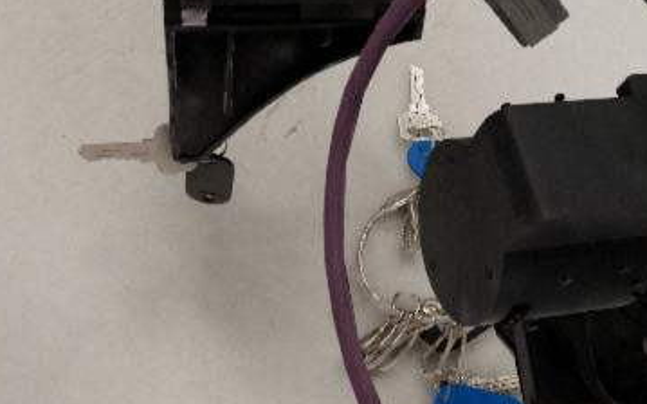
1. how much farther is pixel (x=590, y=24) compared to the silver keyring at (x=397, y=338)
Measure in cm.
12.0
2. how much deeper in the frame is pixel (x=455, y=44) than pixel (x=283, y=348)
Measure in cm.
9.3
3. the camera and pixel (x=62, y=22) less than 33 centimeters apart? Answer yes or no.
no
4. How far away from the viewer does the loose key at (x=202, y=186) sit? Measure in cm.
52.0
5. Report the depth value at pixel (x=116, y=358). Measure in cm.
53.7
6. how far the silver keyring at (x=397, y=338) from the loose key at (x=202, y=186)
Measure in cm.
12.1
